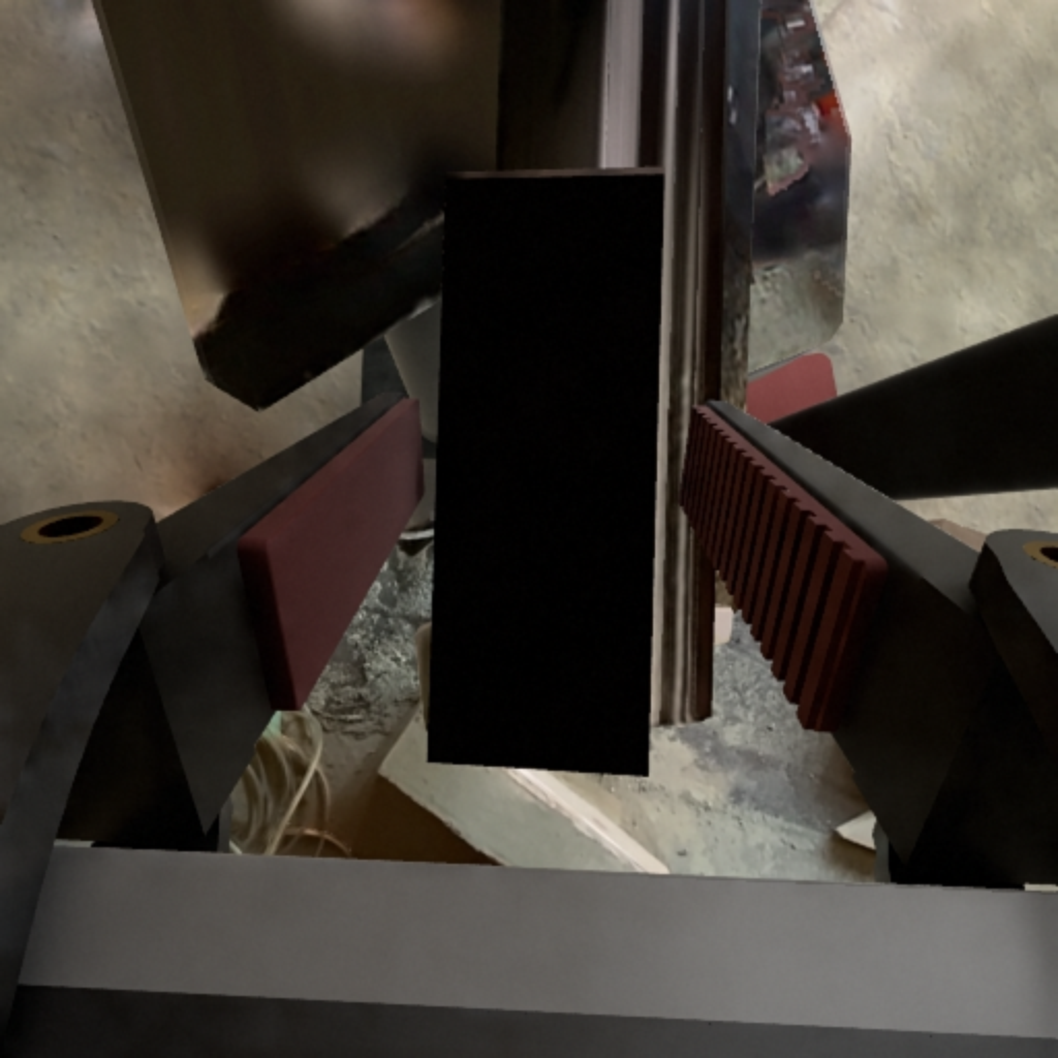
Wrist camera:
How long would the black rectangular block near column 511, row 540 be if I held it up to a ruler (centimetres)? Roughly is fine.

12 centimetres

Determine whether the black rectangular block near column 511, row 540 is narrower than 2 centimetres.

no

